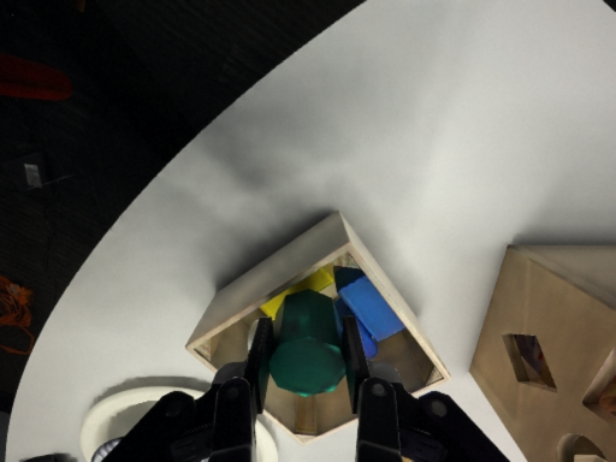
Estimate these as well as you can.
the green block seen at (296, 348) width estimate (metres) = 0.036
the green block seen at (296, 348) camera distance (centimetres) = 12.0
